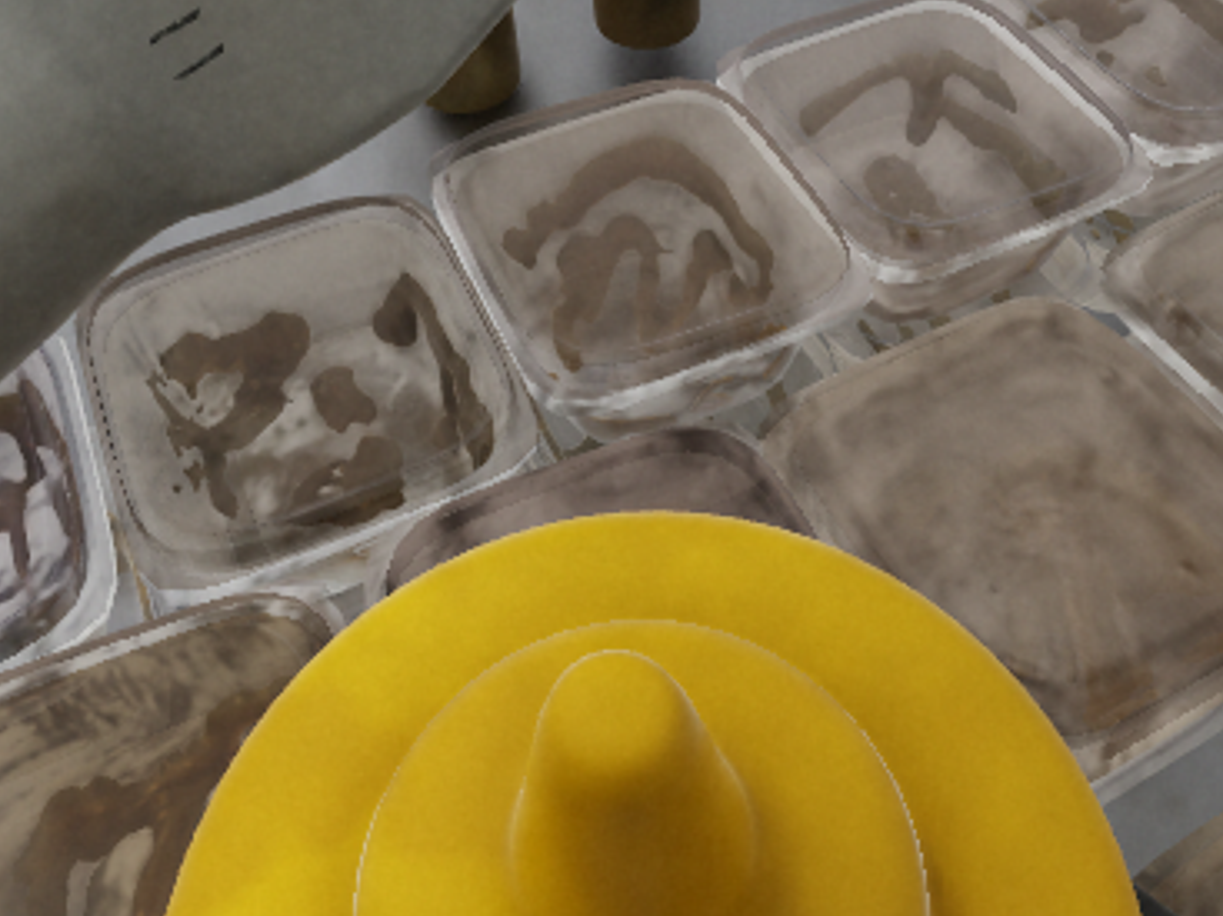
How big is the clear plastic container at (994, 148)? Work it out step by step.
Actual span: about 12.1 cm
Edges: (857, 3), (1032, 275)
Span in the image = sqrt((1032 - 857)^2 + (275 - 3)^2) = 323 px
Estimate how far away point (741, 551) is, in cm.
8.2
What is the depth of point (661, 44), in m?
0.62
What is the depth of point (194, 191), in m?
0.28
